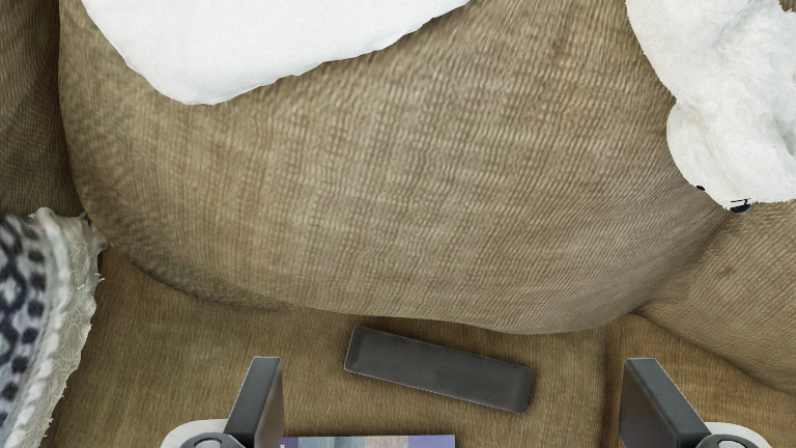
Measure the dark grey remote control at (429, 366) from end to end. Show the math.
Real size ≈ 18.2 cm
Edges: (349, 347), (530, 392)
Size in pixels = √((530 - 349)² + (392 - 347)²) = 187 px
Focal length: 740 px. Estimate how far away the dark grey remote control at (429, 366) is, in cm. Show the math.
Depth = focal length · real size / size in pixels = 740 · 18.2 / 187 = 72.0 cm
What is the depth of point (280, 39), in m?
0.403
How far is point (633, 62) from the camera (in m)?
0.431
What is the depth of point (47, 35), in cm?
53.7
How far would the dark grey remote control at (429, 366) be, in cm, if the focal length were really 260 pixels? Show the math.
Depth = focal length · real size / size in pixels = 260 · 18.2 / 187 = 25.3 cm
